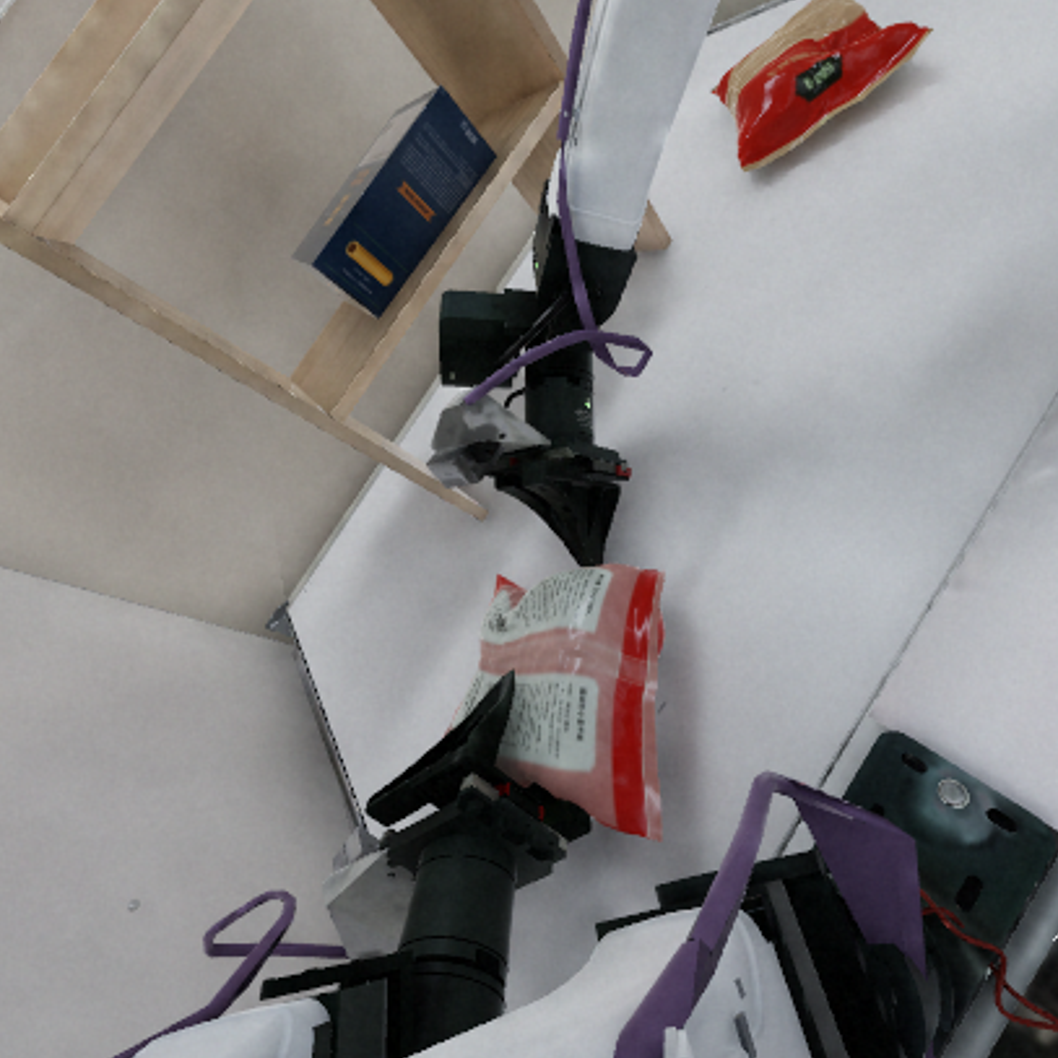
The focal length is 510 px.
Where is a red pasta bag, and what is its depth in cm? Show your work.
Location: (575, 703)
Edges: (552, 795), (555, 575)
Span in the image = √((555 - 552)² + (795 - 575)²) = 220 px
Actual span ≈ 13.7 cm
Depth = focal length × actual span / span in the image = 510 × 13.7 / 220 = 31.8 cm
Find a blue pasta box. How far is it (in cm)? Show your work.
Location: (386, 232)
Edges: (332, 290), (462, 111)
Span in the image = √((462 - 332)² + (290 - 111)²) = 221 px
Actual span ≈ 19.7 cm
Depth = focal length × actual span / span in the image = 510 × 19.7 / 221 = 45.5 cm
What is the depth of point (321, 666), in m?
0.666
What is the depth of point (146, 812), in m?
0.436
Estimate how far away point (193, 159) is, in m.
0.585
